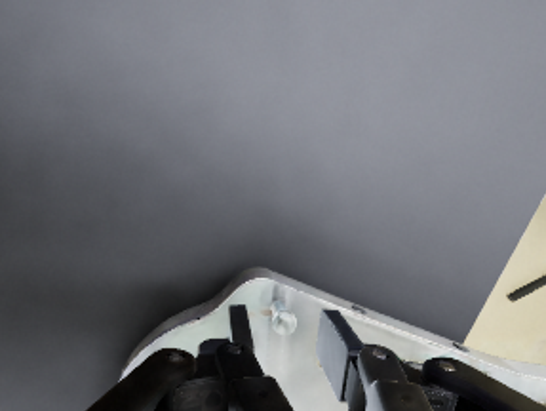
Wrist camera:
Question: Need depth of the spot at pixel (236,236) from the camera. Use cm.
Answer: 21.9 cm

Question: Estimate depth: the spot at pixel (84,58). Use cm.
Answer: 19.7 cm

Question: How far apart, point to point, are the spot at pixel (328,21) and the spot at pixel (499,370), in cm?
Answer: 20.5 cm

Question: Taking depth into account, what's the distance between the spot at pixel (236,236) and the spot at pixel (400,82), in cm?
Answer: 10.9 cm

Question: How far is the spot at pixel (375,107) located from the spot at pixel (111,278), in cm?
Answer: 16.4 cm

